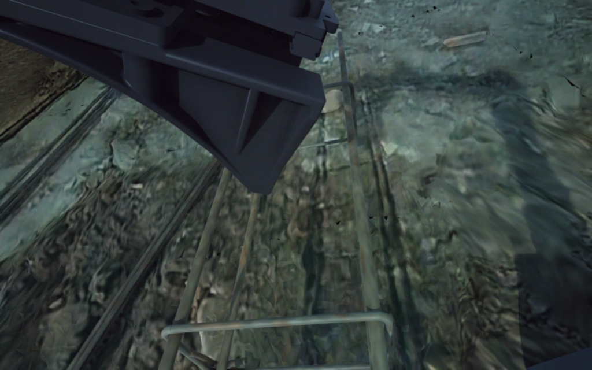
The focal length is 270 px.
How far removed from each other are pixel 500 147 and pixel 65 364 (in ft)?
2.988

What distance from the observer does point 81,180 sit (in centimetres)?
86.4

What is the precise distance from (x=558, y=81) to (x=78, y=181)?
1.394 metres

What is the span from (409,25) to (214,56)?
1233 millimetres

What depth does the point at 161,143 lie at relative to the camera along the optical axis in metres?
0.885

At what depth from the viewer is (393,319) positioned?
37.9cm

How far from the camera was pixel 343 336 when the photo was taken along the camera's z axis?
1.223ft

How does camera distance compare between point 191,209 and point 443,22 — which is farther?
point 443,22

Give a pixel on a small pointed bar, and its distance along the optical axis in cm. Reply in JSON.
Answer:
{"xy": [459, 41], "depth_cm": 89.4}

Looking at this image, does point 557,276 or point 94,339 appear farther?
point 94,339

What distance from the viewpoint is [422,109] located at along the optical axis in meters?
0.707

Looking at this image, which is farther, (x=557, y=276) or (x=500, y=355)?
(x=557, y=276)

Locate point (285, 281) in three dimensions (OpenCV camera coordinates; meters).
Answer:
(-0.018, 0.159, 0.450)

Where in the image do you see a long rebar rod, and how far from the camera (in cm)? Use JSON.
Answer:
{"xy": [140, 270], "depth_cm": 49.9}

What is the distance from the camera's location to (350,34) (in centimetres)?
113.6

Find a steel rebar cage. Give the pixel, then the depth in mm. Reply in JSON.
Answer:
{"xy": [175, 336], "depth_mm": 170}

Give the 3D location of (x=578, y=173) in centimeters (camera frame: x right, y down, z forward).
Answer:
(53.6, -2.2, 51.5)

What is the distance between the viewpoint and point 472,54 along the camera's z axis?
2.773 feet

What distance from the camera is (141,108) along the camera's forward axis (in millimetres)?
1104

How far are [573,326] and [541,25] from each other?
3.127 ft
